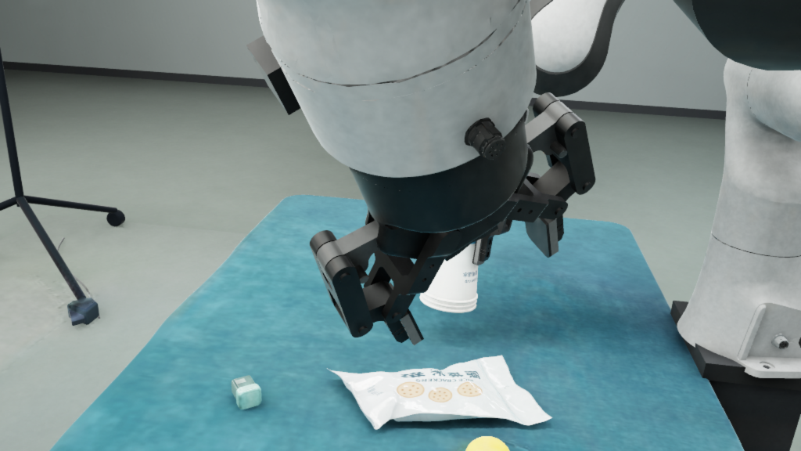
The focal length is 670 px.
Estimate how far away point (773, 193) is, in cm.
77.1
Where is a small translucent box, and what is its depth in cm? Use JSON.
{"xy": [247, 391], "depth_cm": 71.9}
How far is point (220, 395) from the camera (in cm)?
74.7
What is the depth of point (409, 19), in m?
0.183
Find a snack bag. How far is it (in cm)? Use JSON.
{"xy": [457, 382], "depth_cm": 73.6}
